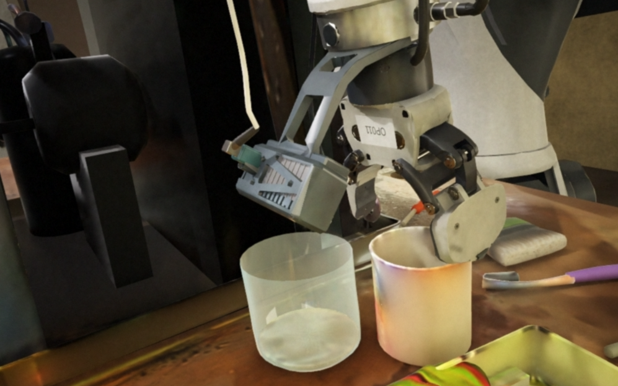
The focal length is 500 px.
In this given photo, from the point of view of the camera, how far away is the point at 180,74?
45.0 cm

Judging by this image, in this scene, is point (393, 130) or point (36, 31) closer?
point (393, 130)

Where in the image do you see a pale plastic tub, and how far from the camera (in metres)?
(298, 275), 0.449 metres

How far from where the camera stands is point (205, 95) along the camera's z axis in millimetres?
448

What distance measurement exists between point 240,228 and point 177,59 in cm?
16.8

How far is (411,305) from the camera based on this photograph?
358mm

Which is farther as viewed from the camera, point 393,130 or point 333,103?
point 393,130

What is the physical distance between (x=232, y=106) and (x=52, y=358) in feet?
0.832

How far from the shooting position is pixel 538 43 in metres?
0.824

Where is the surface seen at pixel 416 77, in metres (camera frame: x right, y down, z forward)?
(0.066, -0.071, 0.307)

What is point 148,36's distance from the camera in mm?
498

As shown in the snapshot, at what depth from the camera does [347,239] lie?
59.8 centimetres

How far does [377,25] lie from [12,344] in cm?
36.4

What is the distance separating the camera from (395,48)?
288mm

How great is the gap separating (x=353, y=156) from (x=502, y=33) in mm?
575

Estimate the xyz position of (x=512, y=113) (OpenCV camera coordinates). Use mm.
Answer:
(346, -135, 854)

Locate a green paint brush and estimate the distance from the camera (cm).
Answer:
(523, 247), 50.6 cm

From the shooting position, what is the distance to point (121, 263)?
52.9 centimetres

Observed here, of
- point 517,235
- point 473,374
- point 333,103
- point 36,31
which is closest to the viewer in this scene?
point 333,103
